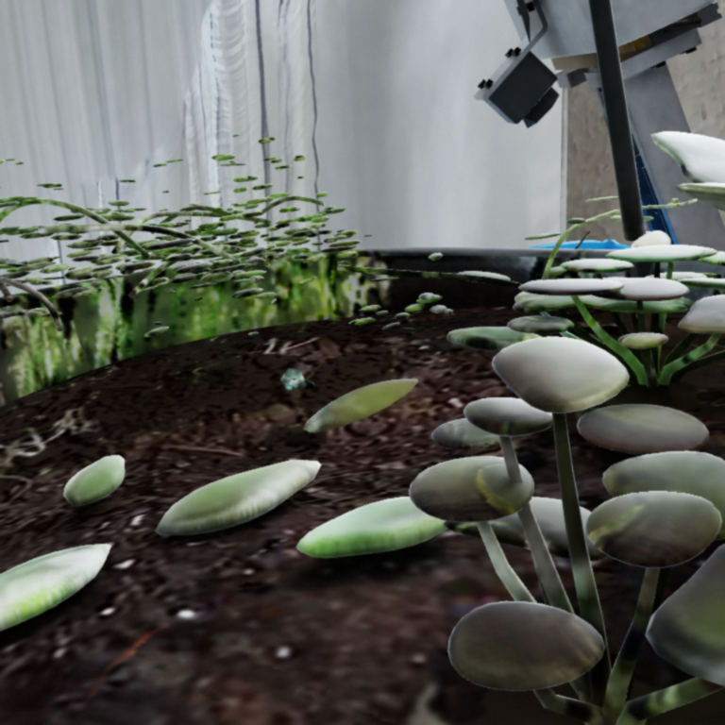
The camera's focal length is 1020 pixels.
[request] Check whether the distance from the camera to the slender loose leaf at pixel column 24, row 591 is below 0.07m.
[reply] no
[request] Estimate depth: point column 466, row 278.
[reply] 0.267m, roughly.
[request] point column 105, row 284 further from lens than the olive fallen leaf at pixel column 351, row 407
[reply] yes
[request] I need to know which is nearer the camera, the loose green succulent leaf at pixel column 345, row 532 or the short loose leaf at pixel column 77, row 487.
[reply] Pretty sure it's the loose green succulent leaf.
[request] Nearer to camera: point column 603, row 392, or point column 352, row 386?
[reply] Point column 603, row 392 is in front.
[request] How far is point column 649, row 513 from where the picture was taken?
[reply] Somewhere near 0.089m.
[request] Depth of point column 503, row 721 from the viewer?
[reply] 0.112m or so.
